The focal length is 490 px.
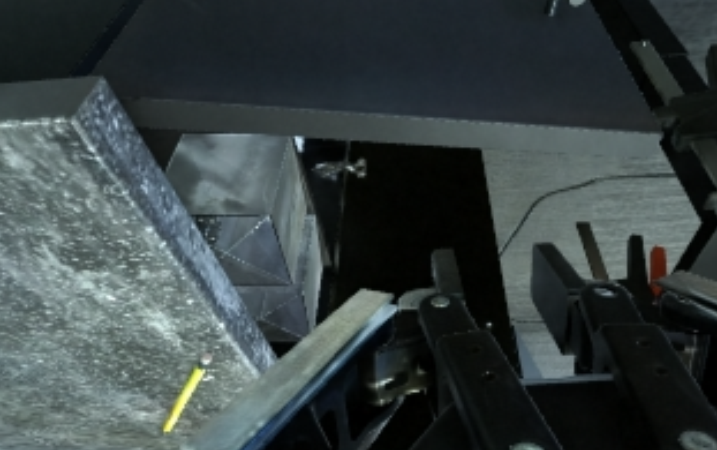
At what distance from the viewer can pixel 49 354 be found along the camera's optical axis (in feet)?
1.288

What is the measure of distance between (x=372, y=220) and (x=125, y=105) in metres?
0.741

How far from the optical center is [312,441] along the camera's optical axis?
0.268 feet

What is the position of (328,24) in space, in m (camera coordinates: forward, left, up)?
(0.316, 0.015, 0.127)

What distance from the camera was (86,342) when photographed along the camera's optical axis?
37.6 cm

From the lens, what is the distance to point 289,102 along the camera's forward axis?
0.853 feet

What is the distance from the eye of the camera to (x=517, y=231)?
1.505 m

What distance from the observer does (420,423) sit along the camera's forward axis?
704 millimetres

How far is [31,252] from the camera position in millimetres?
296

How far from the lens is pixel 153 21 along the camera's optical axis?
12.24 inches

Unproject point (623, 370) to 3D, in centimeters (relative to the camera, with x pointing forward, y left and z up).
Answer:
(8.4, -5.0, -2.7)

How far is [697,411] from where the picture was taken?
7.1 cm

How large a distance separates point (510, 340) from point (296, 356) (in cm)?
74.1

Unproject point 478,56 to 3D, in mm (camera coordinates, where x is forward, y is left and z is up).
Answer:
(296, -77, 103)

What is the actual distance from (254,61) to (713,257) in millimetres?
395
